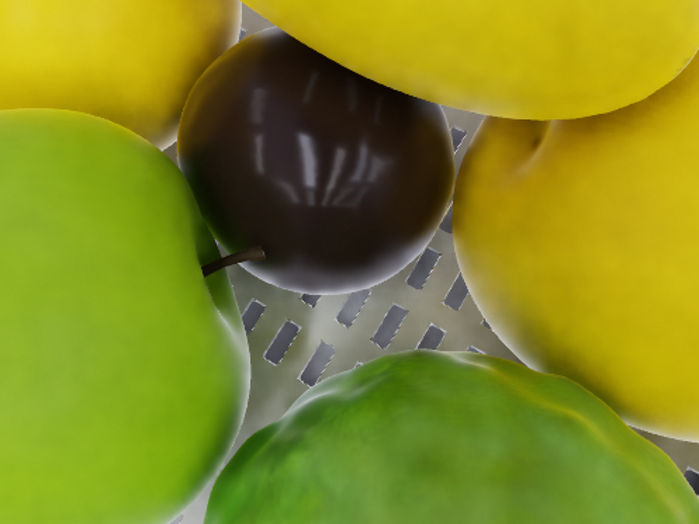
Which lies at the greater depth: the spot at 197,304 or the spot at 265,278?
spot at 265,278
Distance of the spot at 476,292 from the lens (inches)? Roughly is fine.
5
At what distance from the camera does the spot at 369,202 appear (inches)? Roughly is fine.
4
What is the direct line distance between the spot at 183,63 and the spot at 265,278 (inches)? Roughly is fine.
2
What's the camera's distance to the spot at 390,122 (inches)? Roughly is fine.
4
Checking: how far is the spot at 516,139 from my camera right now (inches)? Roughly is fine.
4
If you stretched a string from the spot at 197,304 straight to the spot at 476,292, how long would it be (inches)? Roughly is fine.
2
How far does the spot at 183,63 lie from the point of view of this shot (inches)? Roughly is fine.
5
